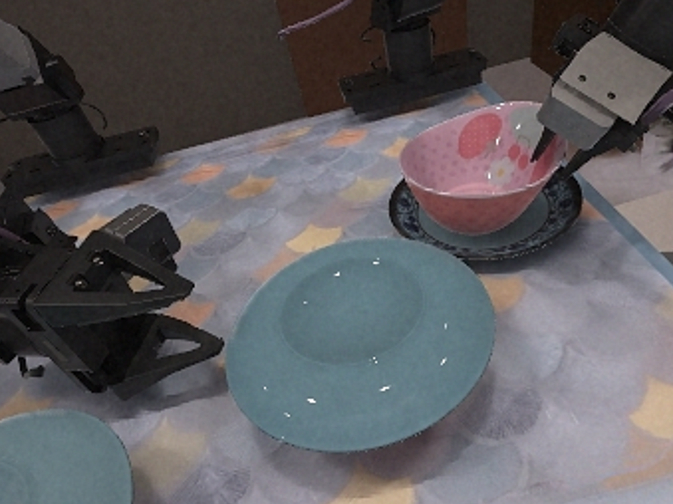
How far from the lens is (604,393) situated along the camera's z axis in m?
0.283

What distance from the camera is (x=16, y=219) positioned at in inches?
15.77

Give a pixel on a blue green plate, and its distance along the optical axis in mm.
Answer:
[338,334], 284 mm

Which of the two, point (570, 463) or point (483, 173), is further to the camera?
point (483, 173)

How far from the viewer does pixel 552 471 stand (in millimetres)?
255

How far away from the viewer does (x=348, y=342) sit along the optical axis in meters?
0.277

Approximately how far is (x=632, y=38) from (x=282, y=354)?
11.82 inches

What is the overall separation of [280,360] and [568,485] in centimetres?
18.2

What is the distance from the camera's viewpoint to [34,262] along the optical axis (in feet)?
1.023

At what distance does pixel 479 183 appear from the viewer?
46.7 cm

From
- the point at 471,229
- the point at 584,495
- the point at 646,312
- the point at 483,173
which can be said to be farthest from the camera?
the point at 483,173

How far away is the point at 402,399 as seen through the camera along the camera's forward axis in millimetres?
244

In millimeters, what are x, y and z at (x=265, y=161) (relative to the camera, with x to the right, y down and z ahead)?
(-90, -117, 639)

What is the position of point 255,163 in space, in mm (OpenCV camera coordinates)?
(-103, -115, 641)

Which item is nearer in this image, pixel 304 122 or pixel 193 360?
pixel 193 360

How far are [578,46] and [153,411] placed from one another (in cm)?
40.3

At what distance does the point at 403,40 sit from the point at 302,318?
17.54 inches

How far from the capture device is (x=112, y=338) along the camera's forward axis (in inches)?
13.85
